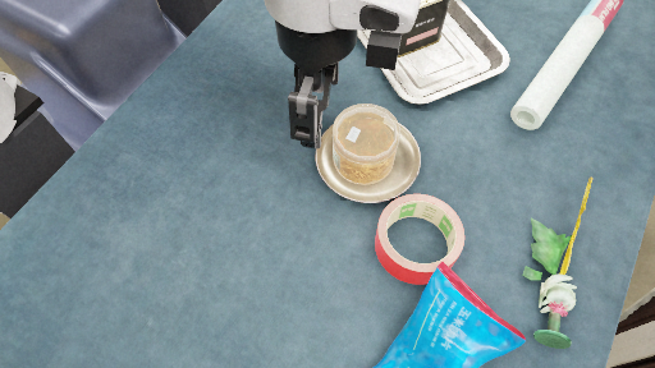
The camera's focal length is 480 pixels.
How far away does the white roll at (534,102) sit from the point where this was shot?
The distance between the lens and the white roll at (534,102) is 0.646 m.
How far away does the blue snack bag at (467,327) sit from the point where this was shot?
The distance between the lens and the blue snack bag at (467,327) is 0.485 m.
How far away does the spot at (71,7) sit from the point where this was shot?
The distance between the lens and the spot at (71,7) is 0.764 m.
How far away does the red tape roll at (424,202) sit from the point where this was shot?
The distance between the lens and the red tape roll at (424,202) is 0.577 m.
